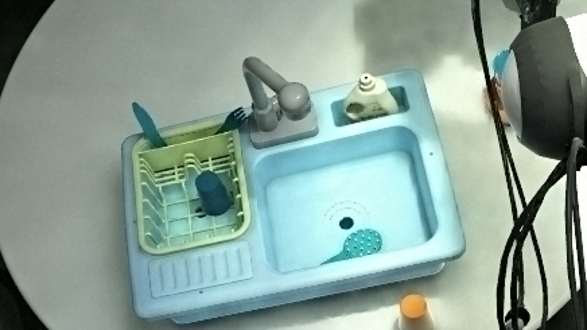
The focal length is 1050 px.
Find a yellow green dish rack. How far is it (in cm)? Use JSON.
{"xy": [183, 151], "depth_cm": 134.9}
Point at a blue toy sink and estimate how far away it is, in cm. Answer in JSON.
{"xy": [380, 174], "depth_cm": 131.2}
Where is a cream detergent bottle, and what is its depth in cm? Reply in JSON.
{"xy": [376, 97], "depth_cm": 126.0}
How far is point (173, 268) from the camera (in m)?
1.26
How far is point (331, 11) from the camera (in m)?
1.50
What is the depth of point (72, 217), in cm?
145.8
